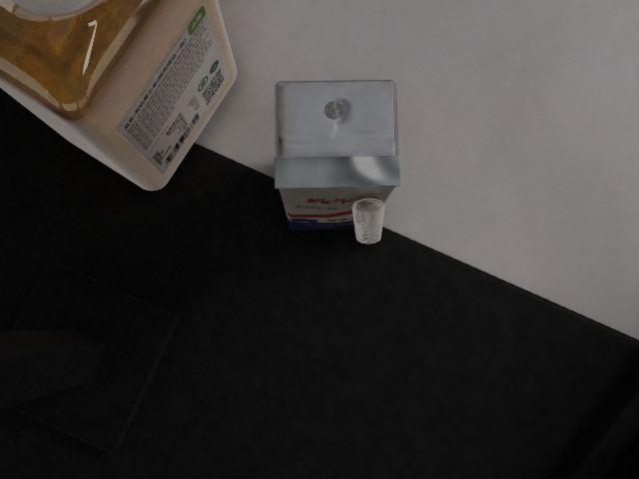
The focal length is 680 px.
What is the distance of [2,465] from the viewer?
322 millimetres

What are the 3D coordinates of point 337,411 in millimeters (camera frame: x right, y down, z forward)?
(9, 82, 326)

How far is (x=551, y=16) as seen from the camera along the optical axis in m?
0.349

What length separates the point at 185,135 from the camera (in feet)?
1.031

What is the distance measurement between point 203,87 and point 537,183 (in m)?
0.169

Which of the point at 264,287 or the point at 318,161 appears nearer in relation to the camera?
the point at 318,161

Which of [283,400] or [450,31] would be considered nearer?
[283,400]

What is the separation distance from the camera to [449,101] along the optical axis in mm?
344

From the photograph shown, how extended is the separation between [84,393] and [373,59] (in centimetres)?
21.6

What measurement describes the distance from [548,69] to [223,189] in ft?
0.576

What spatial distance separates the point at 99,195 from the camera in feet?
1.106

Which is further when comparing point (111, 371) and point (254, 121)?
point (254, 121)

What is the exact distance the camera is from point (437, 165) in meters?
0.340

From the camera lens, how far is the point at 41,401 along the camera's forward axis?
1.050 ft

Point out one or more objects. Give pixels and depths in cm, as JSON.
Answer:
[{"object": "box", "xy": [319, 162], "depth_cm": 23.5}]

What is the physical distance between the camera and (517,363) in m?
0.328

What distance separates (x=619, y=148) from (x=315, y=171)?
0.187 metres

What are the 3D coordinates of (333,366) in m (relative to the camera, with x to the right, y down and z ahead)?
(0.007, 0.061, 0.328)
